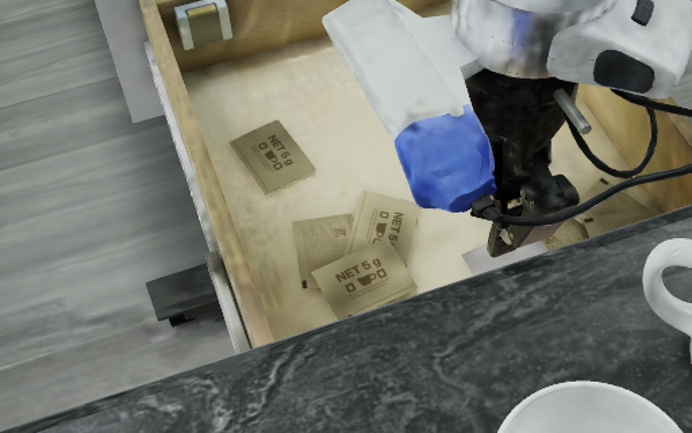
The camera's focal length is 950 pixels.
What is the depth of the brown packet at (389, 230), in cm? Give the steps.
True size: about 4.5 cm
Edge pixels: (353, 222), (411, 235)
Size in the image = sqrt((411 - 353)^2 + (235 - 222)^2) = 59 px
Distance = focal length * true size / size in the image = 950 * 4.5 / 59 = 72.5 cm
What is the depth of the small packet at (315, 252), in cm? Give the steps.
True size: about 3.6 cm
Edge pixels: (297, 255), (345, 248)
Size in the image = sqrt((345 - 297)^2 + (255 - 248)^2) = 49 px
Distance = focal length * true size / size in the image = 950 * 3.6 / 49 = 69.8 cm
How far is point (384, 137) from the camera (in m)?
0.762
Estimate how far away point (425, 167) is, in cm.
47.3
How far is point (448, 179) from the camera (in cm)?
46.6
